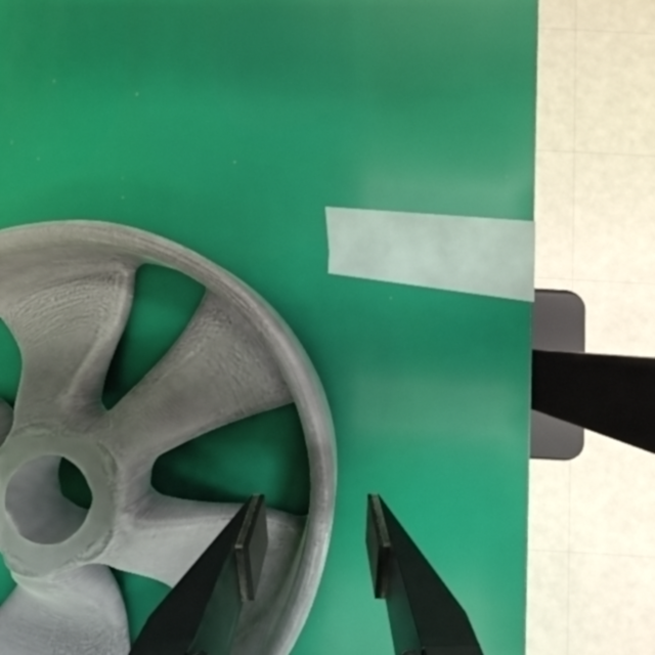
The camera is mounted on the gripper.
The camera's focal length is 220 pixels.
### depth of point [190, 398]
136 millimeters

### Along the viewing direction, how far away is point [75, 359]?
130 millimeters

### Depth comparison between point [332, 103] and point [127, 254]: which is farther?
Point [332, 103]

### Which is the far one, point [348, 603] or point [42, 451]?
Point [348, 603]

